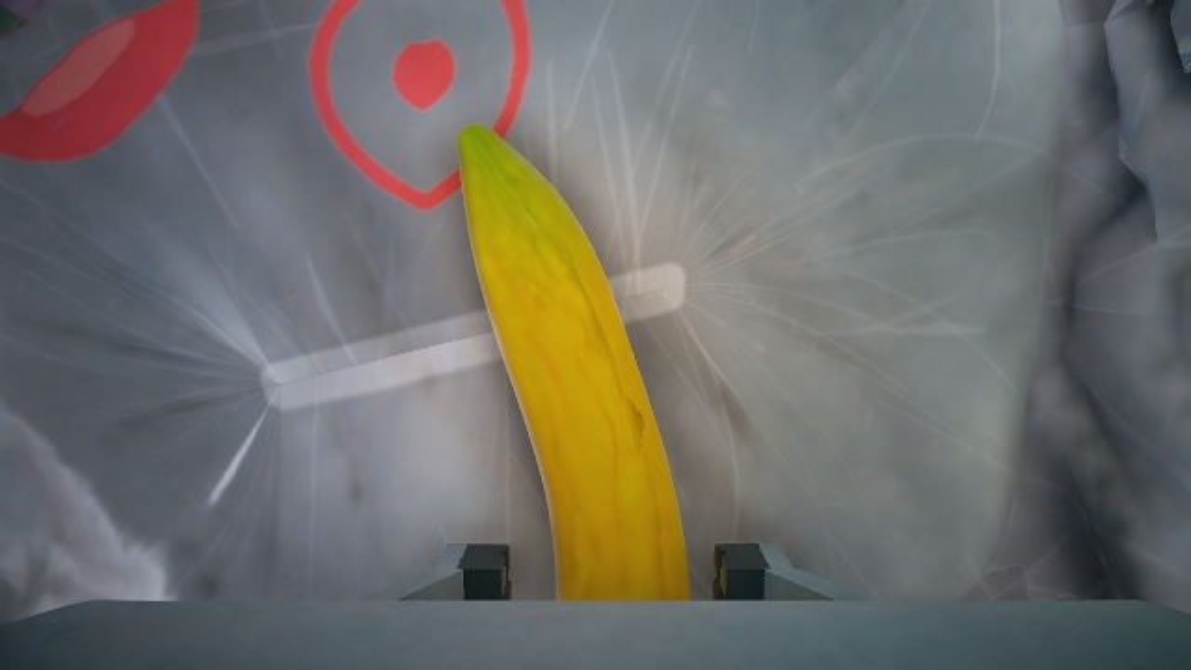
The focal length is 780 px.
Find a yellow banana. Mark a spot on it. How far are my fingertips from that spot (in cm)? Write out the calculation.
Where the fingertips would meet: pixel (611, 571), depth ≈ 18.5 cm
Yellow banana: pixel (602, 391), depth ≈ 15.9 cm
Ahead = object depth - fingertip depth = 15.9 - 18.5 = -2.6 cm
Right of the fingertips ≈ -0.3 cm
Down from the fingertips ≈ -4.5 cm
Straight-line distance = √(ahead² + right² + down²) = √((-2.6)² + (-0.3)² + (-4.5)²) = 5.2 cm
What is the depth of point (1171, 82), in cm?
15.8
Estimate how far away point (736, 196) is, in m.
0.18
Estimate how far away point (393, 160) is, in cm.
17.6
